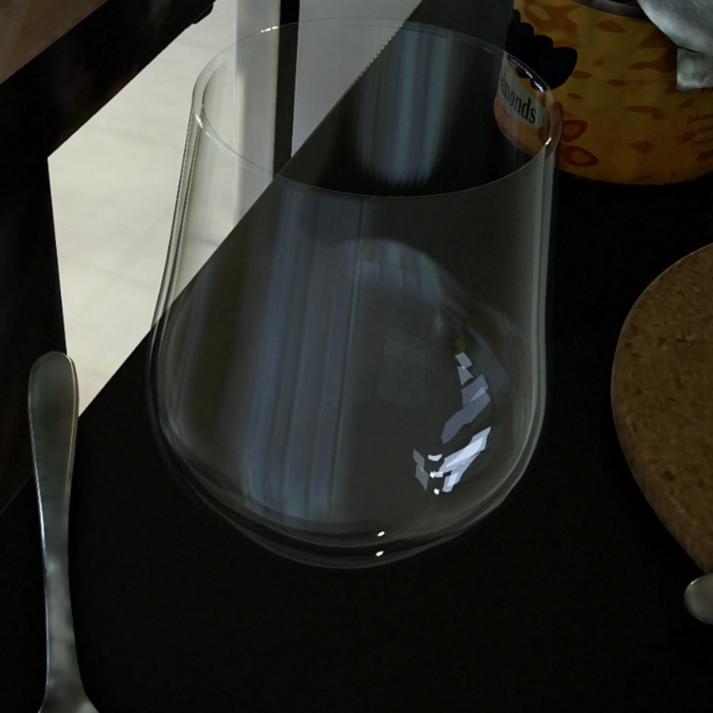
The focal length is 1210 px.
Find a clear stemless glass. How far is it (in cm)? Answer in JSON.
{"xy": [392, 382], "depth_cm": 22.1}
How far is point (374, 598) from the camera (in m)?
0.28
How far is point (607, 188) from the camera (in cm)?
40.2
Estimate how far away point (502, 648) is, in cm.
26.7
